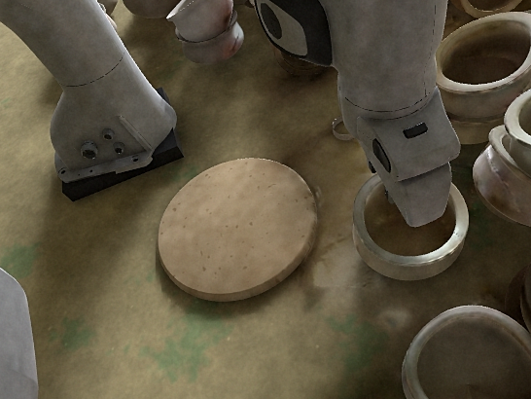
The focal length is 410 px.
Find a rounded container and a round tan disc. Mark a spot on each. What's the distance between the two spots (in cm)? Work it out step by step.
Rounded container: at (214, 49), depth: about 76.0 cm
Round tan disc: at (230, 256), depth: about 55.1 cm
Difference in the image plane: about 38.0 cm
Depth difference = 76.0 - 55.1 = 20.9 cm
Straight-line distance = sqrt(difference in the image plane^2 + depth difference^2) = sqrt(38.0^2 + 20.9^2) = 43.4 cm
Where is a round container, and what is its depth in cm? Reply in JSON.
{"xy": [450, 380], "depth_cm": 43.3}
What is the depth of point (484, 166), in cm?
43.4
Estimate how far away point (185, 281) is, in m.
0.552
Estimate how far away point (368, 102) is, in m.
0.354
